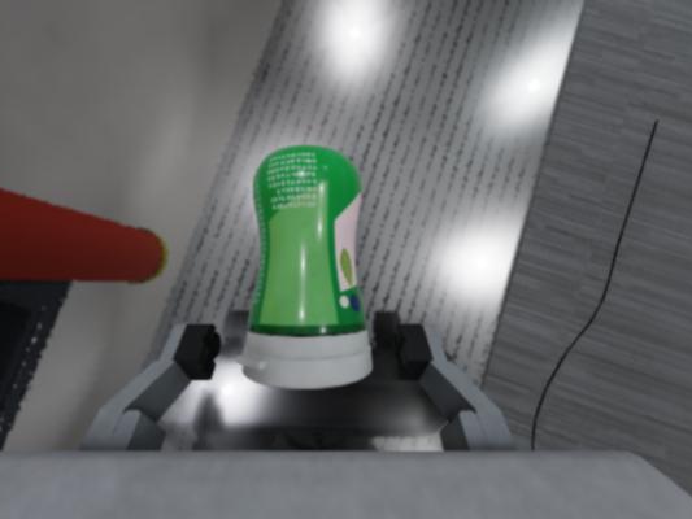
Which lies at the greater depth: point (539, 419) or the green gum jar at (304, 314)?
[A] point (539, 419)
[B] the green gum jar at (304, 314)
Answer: [A] point (539, 419)
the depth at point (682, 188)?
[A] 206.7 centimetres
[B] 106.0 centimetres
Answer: [B] 106.0 centimetres
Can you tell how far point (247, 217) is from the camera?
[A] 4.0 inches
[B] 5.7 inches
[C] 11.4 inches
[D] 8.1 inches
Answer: [B] 5.7 inches
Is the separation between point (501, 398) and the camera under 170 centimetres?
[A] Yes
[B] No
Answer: [A] Yes
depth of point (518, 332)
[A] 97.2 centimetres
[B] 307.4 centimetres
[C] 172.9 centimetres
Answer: [A] 97.2 centimetres
